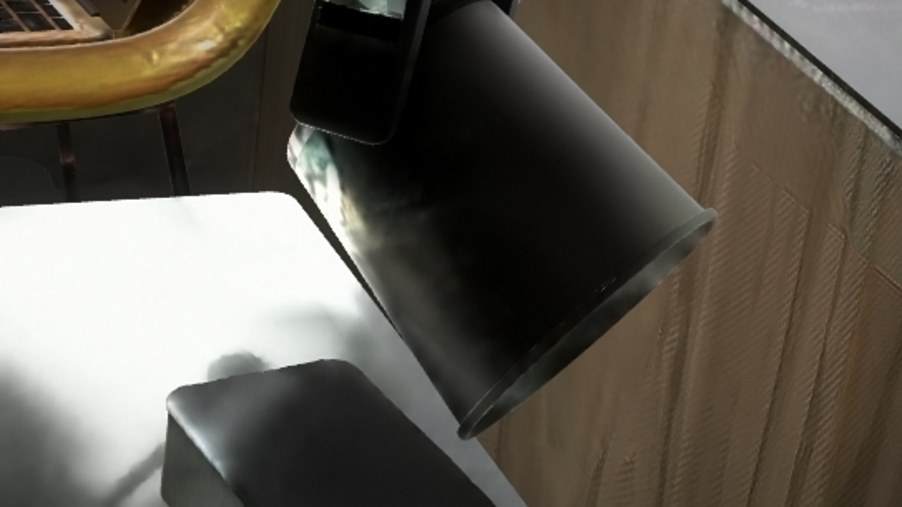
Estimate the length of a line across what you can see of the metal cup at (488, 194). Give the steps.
Real span ~ 6.1 cm
Edge pixels: (375, 297), (592, 101)
Apparent span = sqrt((592 - 375)**2 + (297 - 101)**2) = 292 px
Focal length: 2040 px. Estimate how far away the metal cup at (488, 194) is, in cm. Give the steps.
Distance = focal length * real span / apparent span = 2040 * 6.1 / 292 = 42.6 cm
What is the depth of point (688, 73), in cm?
105.9
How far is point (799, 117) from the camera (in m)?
0.96
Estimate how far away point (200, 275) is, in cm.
59.5
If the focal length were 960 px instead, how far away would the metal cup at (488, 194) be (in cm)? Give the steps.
Distance = focal length * real span / apparent span = 960 * 6.1 / 292 = 20.1 cm
